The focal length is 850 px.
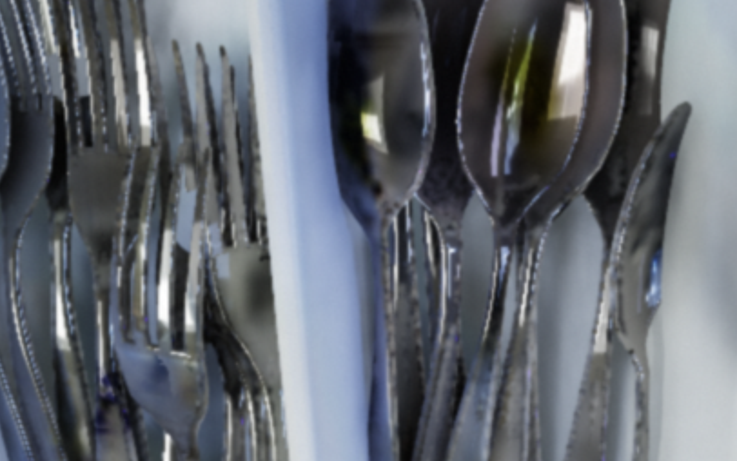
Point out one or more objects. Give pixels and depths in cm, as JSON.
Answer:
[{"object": "spoon", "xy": [536, 91], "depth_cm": 18.8}]

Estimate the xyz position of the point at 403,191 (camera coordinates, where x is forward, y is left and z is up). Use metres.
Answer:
(0.182, -0.008, 0.008)

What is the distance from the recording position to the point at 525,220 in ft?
0.637

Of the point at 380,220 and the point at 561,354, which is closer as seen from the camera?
the point at 380,220

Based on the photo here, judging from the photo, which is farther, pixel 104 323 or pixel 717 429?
pixel 104 323

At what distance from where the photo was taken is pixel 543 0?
0.180 metres

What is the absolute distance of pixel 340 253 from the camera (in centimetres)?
19.1

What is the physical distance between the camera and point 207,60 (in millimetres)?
207

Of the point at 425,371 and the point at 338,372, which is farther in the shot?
the point at 425,371

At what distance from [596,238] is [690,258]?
0.098 ft

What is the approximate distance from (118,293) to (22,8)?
2.78 inches

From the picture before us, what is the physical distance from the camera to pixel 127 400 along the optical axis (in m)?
0.216

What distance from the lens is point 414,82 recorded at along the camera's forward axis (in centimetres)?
17.3

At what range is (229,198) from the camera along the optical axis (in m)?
0.204

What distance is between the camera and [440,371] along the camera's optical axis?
202 millimetres

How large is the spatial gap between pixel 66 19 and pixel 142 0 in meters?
0.017

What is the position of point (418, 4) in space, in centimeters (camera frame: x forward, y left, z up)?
(17.1, -1.0, 4.5)

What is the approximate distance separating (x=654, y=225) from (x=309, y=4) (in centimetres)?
9.4
